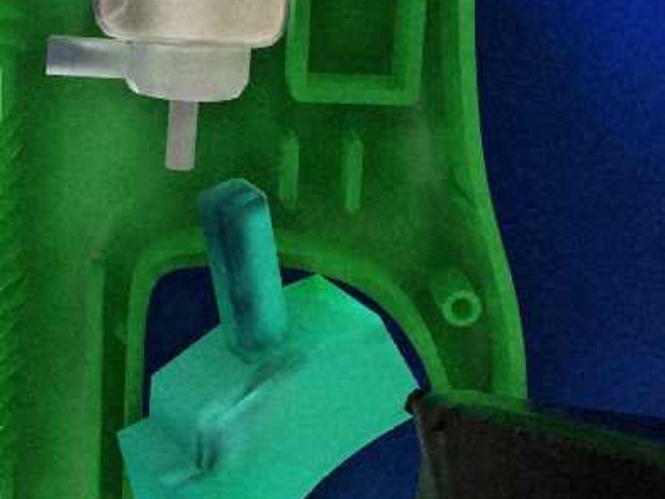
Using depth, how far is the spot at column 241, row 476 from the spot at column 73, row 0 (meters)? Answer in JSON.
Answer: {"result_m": 0.039}
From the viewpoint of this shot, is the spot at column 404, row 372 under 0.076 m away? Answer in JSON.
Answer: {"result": false}
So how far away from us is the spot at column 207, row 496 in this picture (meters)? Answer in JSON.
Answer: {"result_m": 0.102}
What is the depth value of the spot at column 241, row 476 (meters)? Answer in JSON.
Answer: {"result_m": 0.104}
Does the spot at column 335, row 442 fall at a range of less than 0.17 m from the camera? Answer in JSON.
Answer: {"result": true}
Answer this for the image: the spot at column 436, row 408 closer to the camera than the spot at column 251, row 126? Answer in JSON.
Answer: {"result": true}
